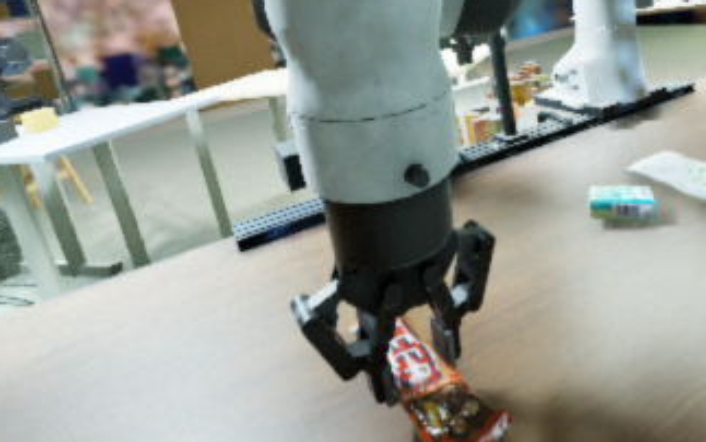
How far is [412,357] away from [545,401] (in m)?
0.098

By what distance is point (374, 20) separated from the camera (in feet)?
0.717

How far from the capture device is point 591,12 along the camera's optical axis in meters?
0.780

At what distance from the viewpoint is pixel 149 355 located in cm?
57.8

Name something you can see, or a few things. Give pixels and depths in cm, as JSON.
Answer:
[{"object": "red packet", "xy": [453, 440], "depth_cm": 31.8}]

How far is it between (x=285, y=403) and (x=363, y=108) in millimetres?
289

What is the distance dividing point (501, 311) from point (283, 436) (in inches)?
7.66

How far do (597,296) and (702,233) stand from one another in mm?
155

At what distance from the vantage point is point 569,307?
446 mm

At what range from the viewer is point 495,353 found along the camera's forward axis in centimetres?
42.8

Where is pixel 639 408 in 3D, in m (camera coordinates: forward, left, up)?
(0.339, -0.196, -0.123)

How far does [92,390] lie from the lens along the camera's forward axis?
1.815 ft

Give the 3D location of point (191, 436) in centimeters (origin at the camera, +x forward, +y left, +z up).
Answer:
(46.0, 10.3, -14.6)

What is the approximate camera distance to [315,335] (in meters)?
0.328

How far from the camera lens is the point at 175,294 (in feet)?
2.231
